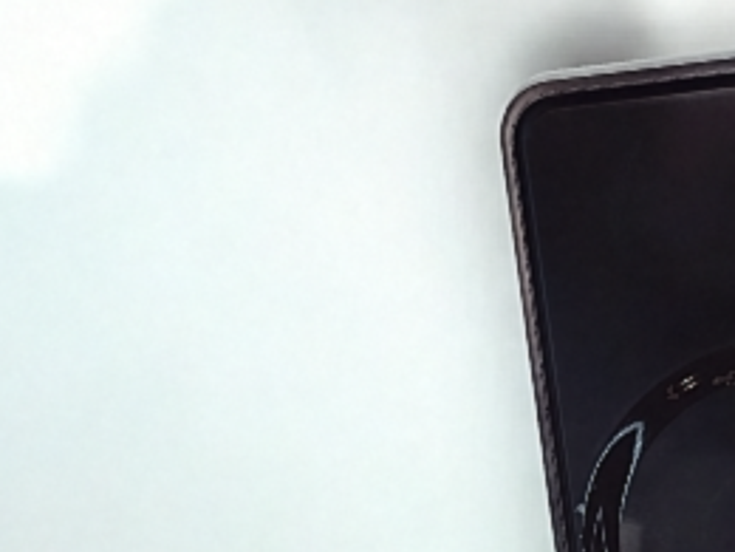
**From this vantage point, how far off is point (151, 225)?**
I'd say 19.7 cm.

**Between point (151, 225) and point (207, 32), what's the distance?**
Around 3.2 cm, point to point.

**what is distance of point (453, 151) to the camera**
18.5 cm from the camera.

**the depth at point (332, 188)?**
19.0 cm or so.

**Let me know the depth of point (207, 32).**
Its depth is about 18.6 cm.

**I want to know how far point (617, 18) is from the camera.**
Close to 17.5 cm.

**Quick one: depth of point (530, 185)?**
Approximately 16.5 cm.

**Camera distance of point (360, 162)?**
It's about 18.8 cm away.

